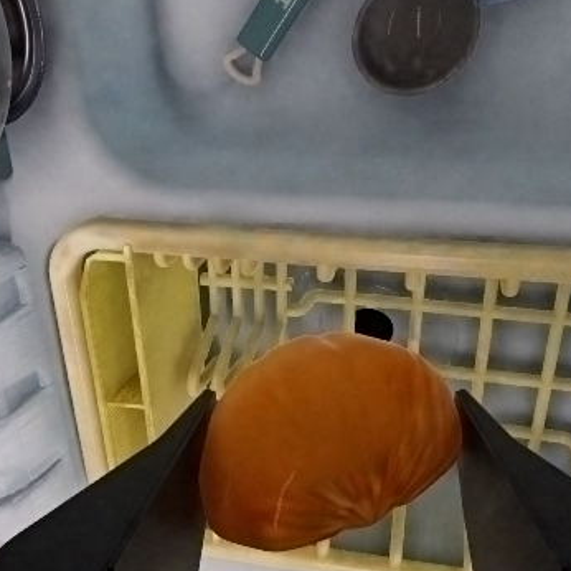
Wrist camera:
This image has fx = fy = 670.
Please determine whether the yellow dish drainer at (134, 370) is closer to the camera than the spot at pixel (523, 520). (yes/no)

no

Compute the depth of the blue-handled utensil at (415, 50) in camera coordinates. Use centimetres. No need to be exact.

about 21 cm

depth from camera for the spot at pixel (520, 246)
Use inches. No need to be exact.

about 7 in

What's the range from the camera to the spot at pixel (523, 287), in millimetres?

about 237 mm

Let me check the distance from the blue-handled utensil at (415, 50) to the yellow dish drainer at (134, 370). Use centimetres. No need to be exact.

about 14 cm

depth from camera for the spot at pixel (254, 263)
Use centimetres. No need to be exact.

about 19 cm

